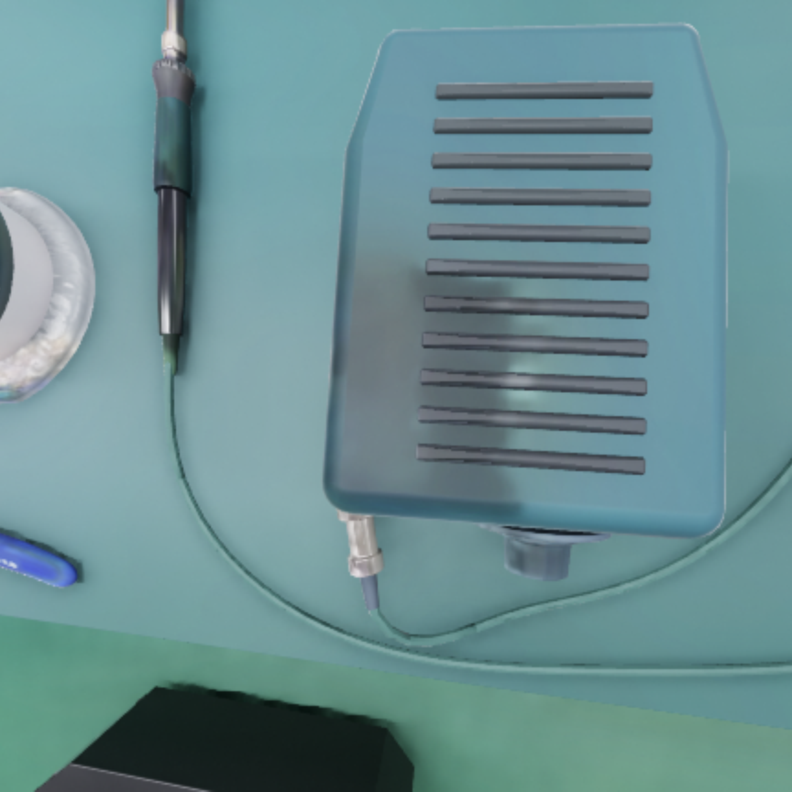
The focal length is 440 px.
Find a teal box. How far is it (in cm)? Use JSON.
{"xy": [569, 206], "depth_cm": 12.9}
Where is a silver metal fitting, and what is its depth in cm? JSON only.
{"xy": [365, 560], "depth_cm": 16.7}
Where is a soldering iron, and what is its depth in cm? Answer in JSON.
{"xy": [175, 270], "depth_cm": 22.1}
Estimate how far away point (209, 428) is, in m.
0.227
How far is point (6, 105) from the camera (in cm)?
25.1
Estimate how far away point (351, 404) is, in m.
0.130
